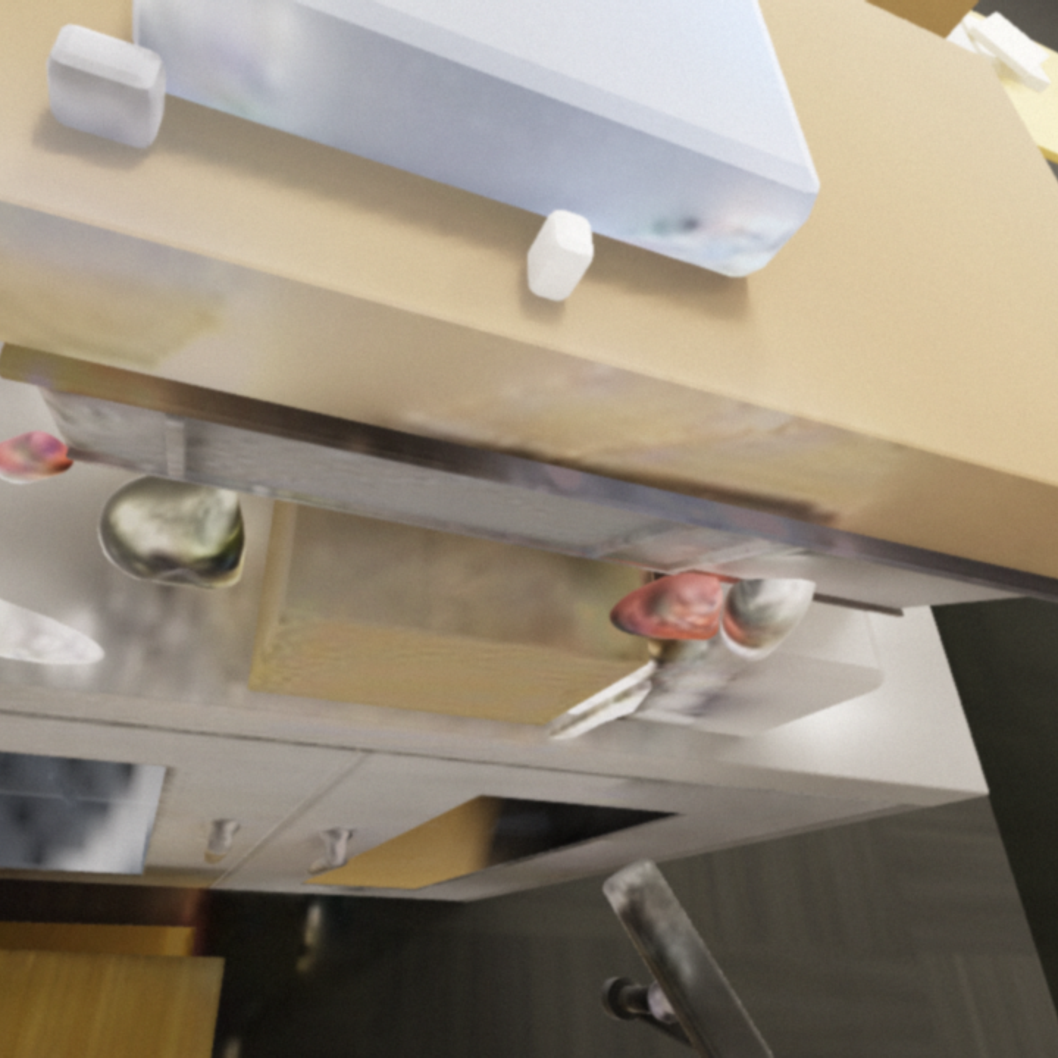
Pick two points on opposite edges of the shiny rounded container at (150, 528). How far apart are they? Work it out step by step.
Actual size ≈ 7.8 cm
Edge pixels: (98, 519), (245, 545)
Size in the image = √((245 - 98)² + (545 - 519)²) = 149 px
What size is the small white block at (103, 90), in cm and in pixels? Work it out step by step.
Actual size ≈ 2.3 cm
Edge pixels: (89, 133), (120, 39)
Size in the image = √((120 - 89)² + (133 - 39)²) = 99 px
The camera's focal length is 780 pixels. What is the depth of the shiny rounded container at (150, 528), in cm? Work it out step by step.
Depth = focal length × actual size / size in the image = 780 × 7.8 / 149 = 40.8 cm
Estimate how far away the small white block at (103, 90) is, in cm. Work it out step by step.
Depth = focal length × actual size / size in the image = 780 × 2.3 / 99 = 18.1 cm
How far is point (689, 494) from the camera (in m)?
0.279
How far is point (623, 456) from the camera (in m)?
0.259
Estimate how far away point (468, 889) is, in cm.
125.4
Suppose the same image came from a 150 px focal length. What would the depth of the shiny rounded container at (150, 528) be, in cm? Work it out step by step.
Depth = focal length × actual size / size in the image = 150 × 7.8 / 149 = 7.9 cm
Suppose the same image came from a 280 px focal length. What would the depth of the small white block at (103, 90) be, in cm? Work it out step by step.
Depth = focal length × actual size / size in the image = 280 × 2.3 / 99 = 6.5 cm
